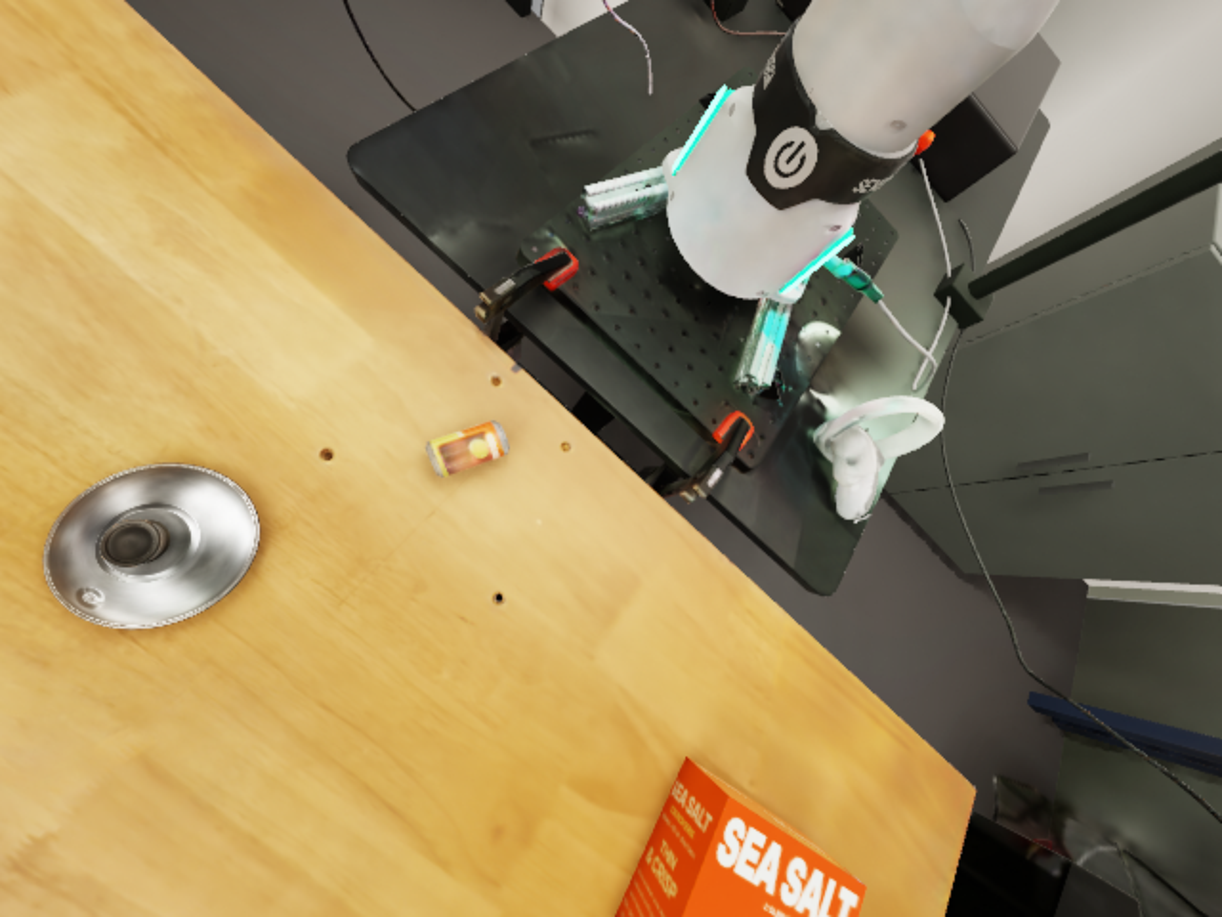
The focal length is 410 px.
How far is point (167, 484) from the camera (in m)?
0.244
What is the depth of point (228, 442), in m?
0.269
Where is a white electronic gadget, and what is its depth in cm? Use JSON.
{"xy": [852, 465], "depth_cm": 40.1}
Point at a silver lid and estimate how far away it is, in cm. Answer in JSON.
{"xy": [157, 564], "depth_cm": 23.1}
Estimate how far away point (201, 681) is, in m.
0.241
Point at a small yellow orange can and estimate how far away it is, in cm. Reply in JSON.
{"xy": [484, 449], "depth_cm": 29.8}
